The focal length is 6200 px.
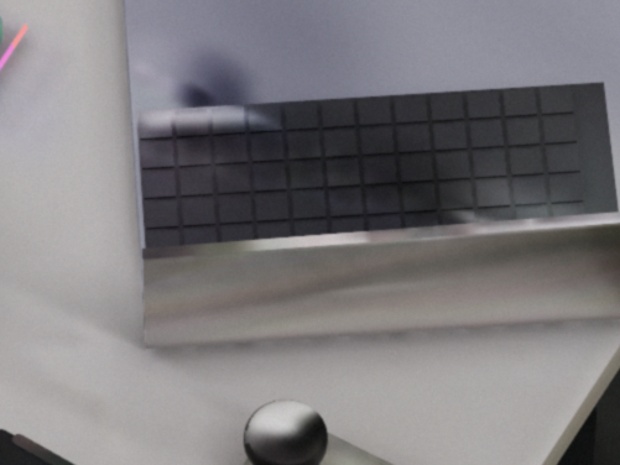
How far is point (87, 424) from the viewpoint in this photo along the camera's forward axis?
2958 mm

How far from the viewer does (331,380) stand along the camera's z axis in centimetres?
297.0

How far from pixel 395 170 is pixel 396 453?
146mm

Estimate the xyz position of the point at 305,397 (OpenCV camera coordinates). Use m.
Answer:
(-0.002, 0.079, 2.965)

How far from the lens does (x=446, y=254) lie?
2812mm

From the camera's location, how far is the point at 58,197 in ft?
9.923

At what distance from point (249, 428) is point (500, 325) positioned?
17.9 centimetres

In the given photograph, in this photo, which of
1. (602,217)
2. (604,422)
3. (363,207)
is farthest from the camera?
(604,422)

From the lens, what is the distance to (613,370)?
2.990 meters

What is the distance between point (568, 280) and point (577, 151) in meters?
0.133

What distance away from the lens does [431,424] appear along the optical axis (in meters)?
2.957

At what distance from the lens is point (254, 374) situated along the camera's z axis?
2972 millimetres

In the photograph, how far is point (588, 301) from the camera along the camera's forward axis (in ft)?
9.645

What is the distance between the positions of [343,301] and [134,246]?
0.491ft

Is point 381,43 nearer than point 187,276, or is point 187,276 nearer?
point 187,276

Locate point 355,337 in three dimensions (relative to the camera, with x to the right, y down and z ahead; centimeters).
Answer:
(2.2, 5.0, 298.2)

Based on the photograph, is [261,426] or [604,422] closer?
[261,426]
